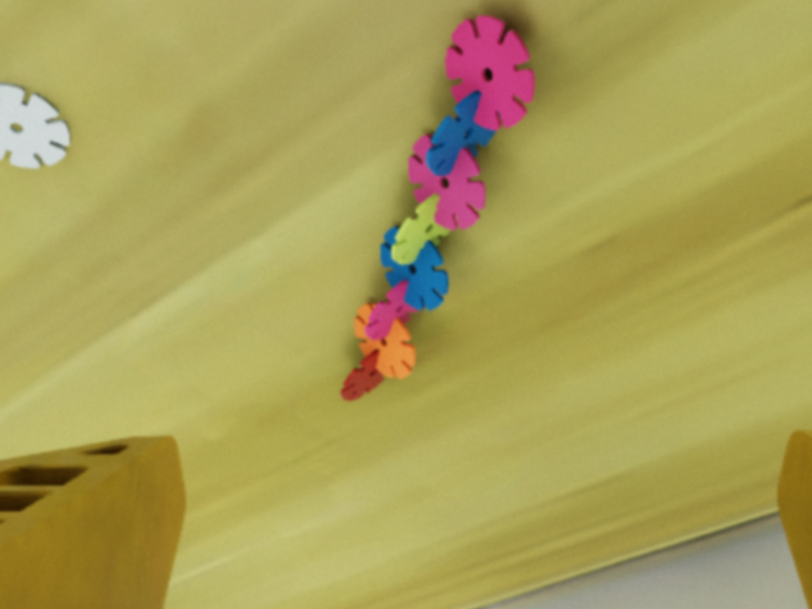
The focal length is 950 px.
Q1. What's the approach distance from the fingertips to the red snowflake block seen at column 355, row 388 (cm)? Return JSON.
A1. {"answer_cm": 21.8}

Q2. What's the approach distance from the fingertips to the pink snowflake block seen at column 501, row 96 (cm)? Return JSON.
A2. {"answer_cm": 16.3}

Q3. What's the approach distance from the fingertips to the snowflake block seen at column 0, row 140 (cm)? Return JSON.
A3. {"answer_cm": 18.9}

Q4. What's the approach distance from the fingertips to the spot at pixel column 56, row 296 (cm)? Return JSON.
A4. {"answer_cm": 22.2}

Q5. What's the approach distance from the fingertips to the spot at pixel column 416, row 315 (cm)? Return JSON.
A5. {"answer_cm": 22.6}

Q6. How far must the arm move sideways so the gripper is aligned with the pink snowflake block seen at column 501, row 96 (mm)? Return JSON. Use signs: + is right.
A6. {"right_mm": 12}

